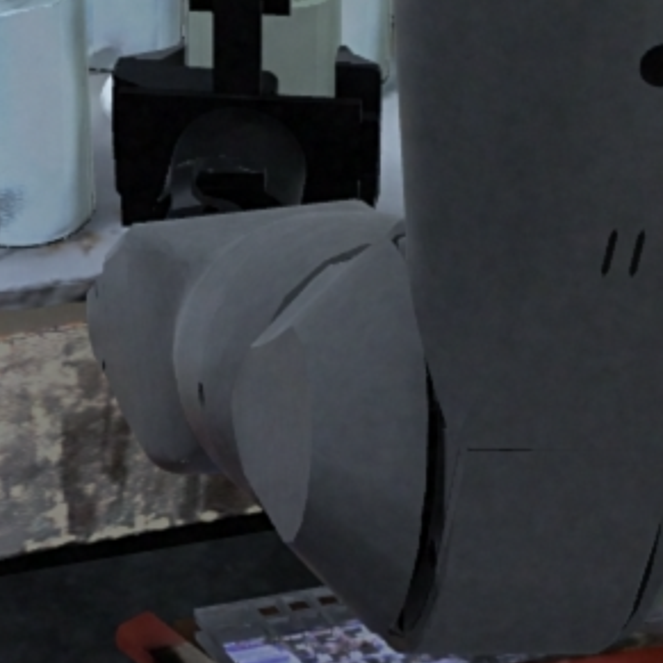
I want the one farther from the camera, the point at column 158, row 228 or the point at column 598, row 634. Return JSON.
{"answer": "point at column 158, row 228"}
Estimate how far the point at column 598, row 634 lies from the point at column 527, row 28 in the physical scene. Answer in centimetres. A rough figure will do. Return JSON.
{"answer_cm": 19}
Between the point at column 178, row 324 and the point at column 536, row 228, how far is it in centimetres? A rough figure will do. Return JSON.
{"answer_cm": 36}
